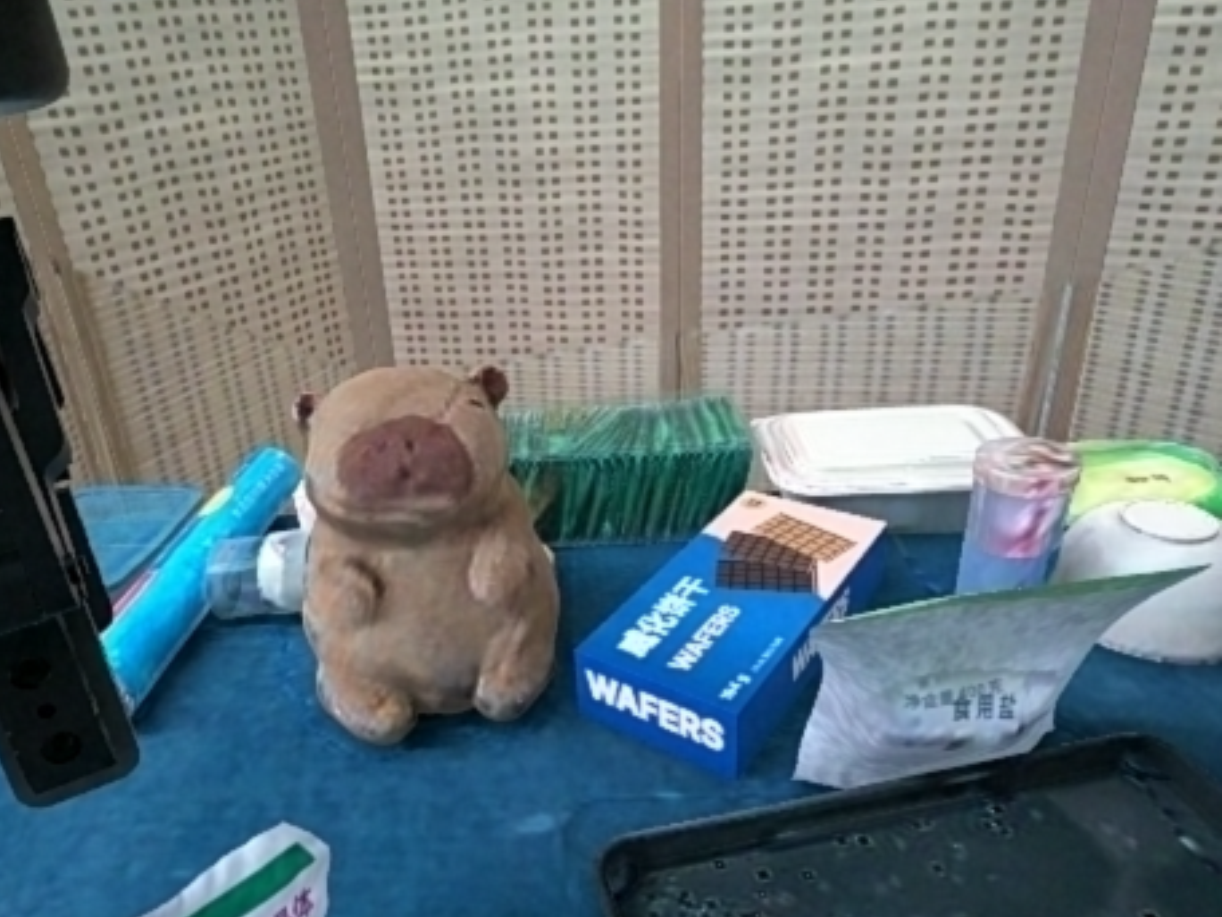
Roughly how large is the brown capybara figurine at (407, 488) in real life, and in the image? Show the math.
Actual span: about 19.0 cm
Edges: (383, 367), (452, 713)
Apparent span = sqrt((452 - 383)^2 + (713 - 367)^2) = 353 px
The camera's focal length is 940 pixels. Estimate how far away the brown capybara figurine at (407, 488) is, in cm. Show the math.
Distance from the camera = focal length * actual span / apparent span = 940 * 19.0 / 353 = 50.6 cm
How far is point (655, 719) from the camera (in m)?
0.487
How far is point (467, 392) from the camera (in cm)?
50.8
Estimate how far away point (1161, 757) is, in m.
0.446
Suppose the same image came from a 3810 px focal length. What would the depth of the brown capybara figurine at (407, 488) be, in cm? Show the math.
Distance from the camera = focal length * actual span / apparent span = 3810 * 19.0 / 353 = 205.1 cm
